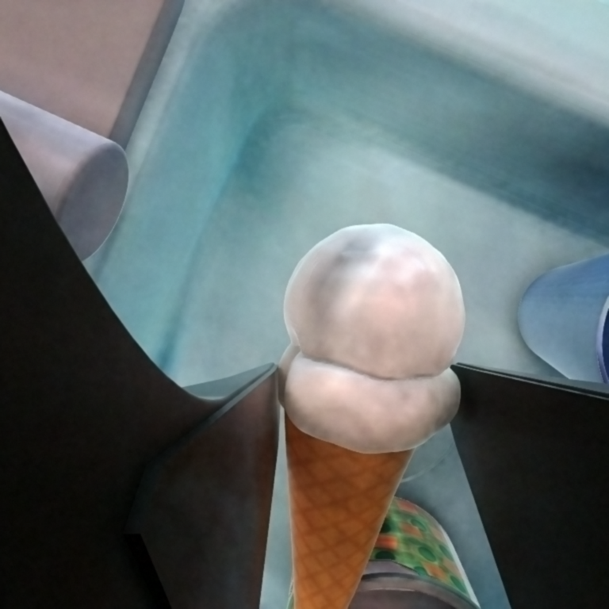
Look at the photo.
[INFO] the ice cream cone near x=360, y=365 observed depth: 93 millimeters
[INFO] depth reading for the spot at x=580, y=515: 67 millimeters
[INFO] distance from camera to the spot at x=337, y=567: 107 millimeters
